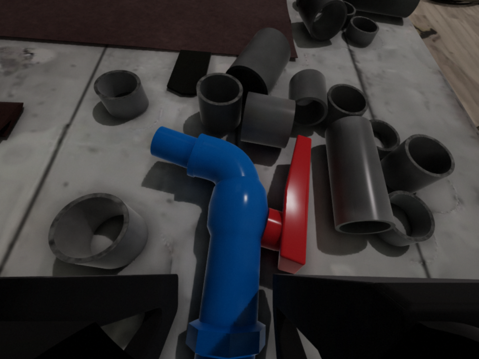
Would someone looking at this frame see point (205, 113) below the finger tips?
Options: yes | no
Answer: no
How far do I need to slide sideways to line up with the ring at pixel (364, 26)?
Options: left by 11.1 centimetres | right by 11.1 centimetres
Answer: right by 11.1 centimetres
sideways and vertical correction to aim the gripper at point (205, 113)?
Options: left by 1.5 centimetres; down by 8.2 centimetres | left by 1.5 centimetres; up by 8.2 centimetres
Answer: left by 1.5 centimetres; up by 8.2 centimetres
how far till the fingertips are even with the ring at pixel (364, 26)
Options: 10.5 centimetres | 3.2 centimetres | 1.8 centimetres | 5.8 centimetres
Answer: 10.5 centimetres
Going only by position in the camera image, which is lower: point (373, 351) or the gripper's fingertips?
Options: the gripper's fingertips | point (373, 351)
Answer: point (373, 351)
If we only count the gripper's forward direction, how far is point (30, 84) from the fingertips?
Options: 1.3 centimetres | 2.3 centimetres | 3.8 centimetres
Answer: 3.8 centimetres
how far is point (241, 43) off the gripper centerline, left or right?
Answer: right by 0.1 centimetres
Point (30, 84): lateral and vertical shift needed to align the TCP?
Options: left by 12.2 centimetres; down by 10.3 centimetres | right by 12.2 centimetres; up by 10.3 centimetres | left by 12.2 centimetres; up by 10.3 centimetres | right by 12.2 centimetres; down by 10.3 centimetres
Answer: left by 12.2 centimetres; up by 10.3 centimetres
